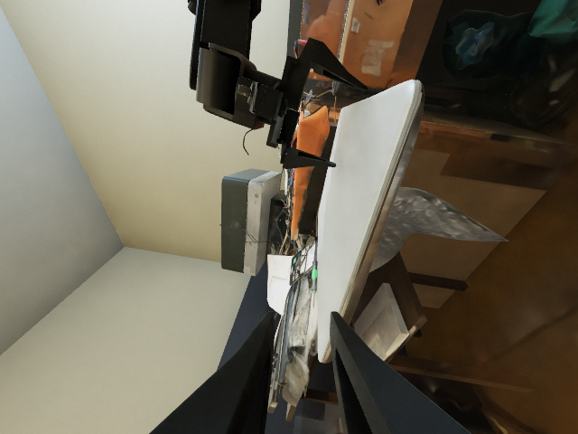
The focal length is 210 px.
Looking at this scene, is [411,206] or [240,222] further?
[240,222]

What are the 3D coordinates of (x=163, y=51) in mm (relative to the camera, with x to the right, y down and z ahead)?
(-703, -940, 1216)

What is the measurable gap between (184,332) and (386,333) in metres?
1.68

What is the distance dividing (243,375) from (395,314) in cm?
48.9

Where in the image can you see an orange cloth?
(317, 130)

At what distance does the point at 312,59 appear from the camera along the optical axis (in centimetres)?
22.7

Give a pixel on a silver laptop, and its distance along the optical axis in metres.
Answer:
(364, 208), 0.145 metres

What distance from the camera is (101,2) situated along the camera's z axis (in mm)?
1138

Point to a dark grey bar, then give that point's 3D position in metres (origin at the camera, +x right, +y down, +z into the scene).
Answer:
[284, 364], at (-0.010, 0.378, 0.533)

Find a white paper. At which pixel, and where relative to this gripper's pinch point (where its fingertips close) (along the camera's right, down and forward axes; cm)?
(277, 267), offset (-5.0, 16.0, 77.7)

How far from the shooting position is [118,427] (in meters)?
1.22

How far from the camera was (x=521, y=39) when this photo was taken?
2.119 feet

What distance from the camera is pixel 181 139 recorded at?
1.50 meters

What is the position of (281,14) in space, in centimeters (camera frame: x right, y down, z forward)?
(-3.3, -101.3, 104.1)

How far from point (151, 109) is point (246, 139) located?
64.1 cm

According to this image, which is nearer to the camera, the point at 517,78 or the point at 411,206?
the point at 411,206

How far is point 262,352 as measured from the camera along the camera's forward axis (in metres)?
0.07

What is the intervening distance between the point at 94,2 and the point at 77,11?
0.412ft

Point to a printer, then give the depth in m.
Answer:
(257, 186), 0.865 m

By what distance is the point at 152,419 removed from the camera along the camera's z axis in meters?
1.25

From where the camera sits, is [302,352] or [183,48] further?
[183,48]

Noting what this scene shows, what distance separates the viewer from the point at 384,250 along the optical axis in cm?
23.7
